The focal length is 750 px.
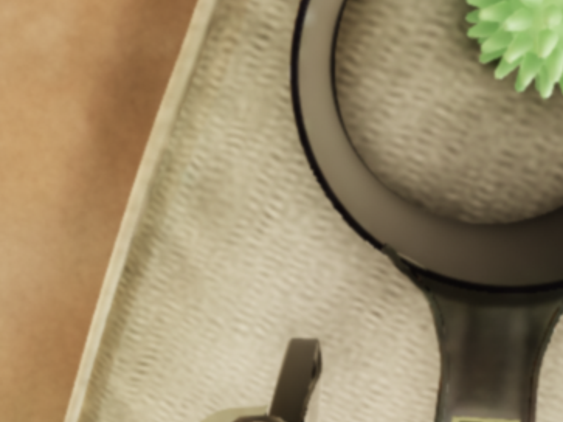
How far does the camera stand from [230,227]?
197mm

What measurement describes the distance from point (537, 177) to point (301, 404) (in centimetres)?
8.4

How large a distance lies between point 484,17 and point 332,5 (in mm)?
33

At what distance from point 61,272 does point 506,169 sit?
554 mm

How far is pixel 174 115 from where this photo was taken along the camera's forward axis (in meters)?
0.199

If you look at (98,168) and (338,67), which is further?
(98,168)

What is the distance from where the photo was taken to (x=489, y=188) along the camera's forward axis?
0.177 m

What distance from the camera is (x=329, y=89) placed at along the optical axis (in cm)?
17.4

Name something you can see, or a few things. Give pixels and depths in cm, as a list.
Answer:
- black measuring cup [478, 267]: 15.8 cm
- green spiky ball [532, 19]: 14.5 cm

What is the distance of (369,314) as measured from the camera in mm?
194

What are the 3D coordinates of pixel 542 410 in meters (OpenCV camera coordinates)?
(0.071, 0.054, 0.198)

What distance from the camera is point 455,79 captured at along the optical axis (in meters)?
0.170

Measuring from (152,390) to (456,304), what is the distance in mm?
105

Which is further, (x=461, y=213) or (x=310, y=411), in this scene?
(x=461, y=213)

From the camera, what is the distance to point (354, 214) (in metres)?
0.152

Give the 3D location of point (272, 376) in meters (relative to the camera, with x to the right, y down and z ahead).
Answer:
(-0.002, 0.045, 0.207)

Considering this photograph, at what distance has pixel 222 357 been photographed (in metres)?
0.210

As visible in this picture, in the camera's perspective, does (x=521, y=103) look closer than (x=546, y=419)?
Yes
